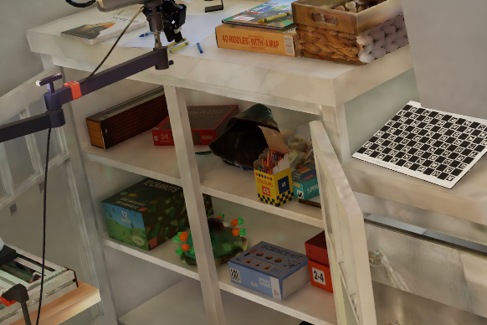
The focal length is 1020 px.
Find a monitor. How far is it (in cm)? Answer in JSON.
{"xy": [476, 28], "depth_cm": 207.4}
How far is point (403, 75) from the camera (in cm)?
237.1
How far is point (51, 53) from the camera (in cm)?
287.3
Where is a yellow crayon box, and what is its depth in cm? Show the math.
Position in the image: (278, 171)
Endpoints: (266, 127), (277, 206)
Span in the image = √((277 − 266)² + (206 − 127)²) = 80 px
Physical span ≈ 19.6 cm
Distance = focal length × physical span ÷ span in the image = 1020 × 19.6 ÷ 80 = 249.9 cm
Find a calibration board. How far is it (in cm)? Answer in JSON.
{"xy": [425, 156], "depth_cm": 216.1}
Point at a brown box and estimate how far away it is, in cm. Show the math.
Position in the image: (112, 126)
Endpoints: (122, 103), (135, 135)
Span in the image = √((135 − 122)² + (135 − 103)²) = 35 px
Physical span ≈ 11.0 cm
Distance = focal length × physical span ÷ span in the image = 1020 × 11.0 ÷ 35 = 320.6 cm
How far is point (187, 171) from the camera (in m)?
2.661
